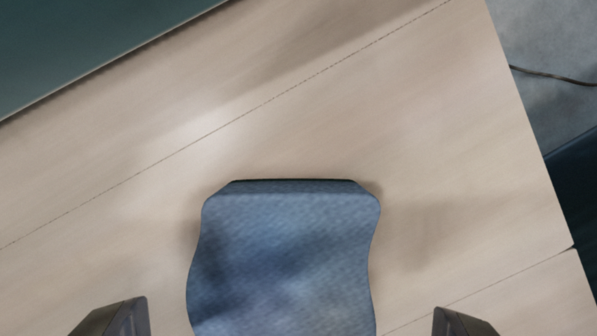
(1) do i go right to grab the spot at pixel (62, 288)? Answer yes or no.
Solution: No.
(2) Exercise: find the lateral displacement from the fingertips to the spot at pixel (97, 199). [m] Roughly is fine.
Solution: Left: 0.10 m.
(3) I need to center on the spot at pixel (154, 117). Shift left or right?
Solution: Left.
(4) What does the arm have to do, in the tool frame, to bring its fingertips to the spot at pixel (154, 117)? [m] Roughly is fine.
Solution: Left: 0.07 m, up: 0.08 m, forward: 0.03 m.
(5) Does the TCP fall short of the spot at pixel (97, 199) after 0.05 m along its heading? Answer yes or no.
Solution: No.
